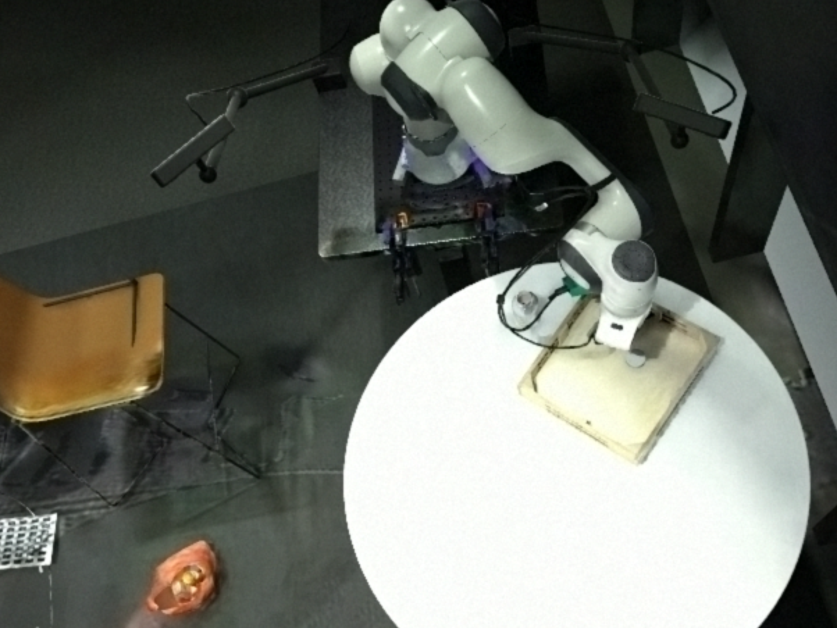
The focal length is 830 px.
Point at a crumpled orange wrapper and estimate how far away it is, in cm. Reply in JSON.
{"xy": [200, 553], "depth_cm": 274.2}
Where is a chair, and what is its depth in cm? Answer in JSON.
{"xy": [100, 335], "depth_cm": 238.3}
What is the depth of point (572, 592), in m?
1.554
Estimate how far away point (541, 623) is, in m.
1.545
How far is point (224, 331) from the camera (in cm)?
314.1
